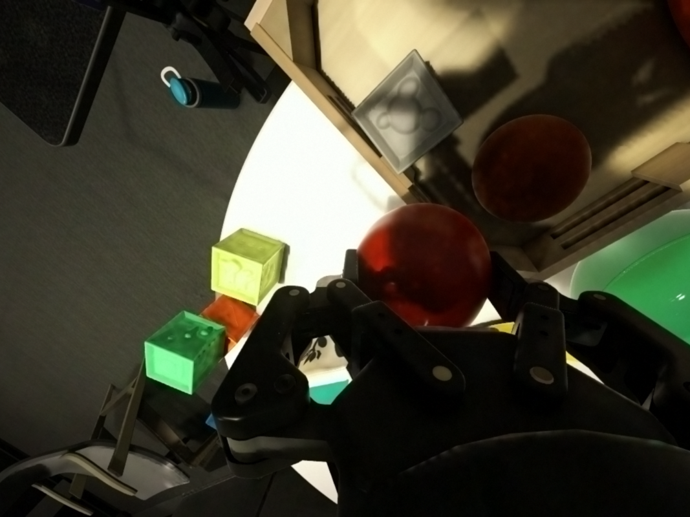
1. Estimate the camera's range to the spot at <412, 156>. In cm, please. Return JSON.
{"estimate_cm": 20}
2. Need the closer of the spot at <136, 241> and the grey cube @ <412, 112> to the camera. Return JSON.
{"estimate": "grey cube @ <412, 112>"}
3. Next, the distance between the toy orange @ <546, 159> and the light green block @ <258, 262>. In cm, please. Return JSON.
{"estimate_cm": 24}
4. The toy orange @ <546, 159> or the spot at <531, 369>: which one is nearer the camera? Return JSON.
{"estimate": "spot at <531, 369>"}
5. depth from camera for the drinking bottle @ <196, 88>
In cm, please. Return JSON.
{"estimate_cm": 80}
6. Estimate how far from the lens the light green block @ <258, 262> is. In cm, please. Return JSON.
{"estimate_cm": 28}
